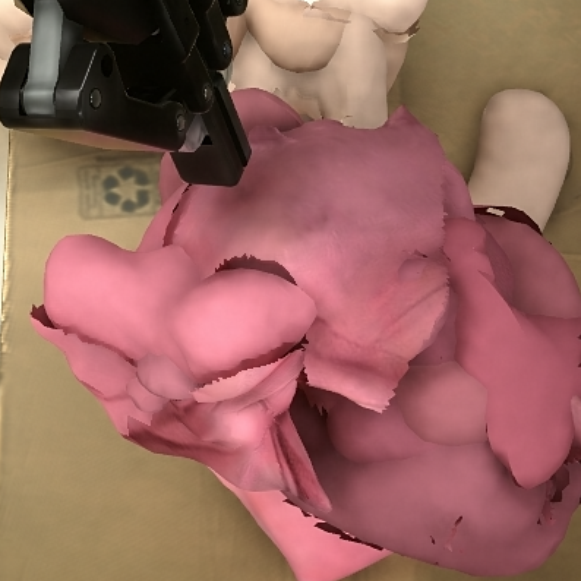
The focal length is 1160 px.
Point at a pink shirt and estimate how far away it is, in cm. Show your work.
Pixel: (357, 423)
Endpoints: (222, 482), (529, 217)
Apparent size = √((529 − 222)² + (482 − 217)²) = 406 px
Actual size ≈ 14.7 cm
Distance from the camera = focal length × actual size / apparent size = 1160 × 14.7 / 406 = 42.0 cm
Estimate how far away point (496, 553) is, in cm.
39.9
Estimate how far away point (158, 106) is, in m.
0.323
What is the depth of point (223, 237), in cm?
37.4
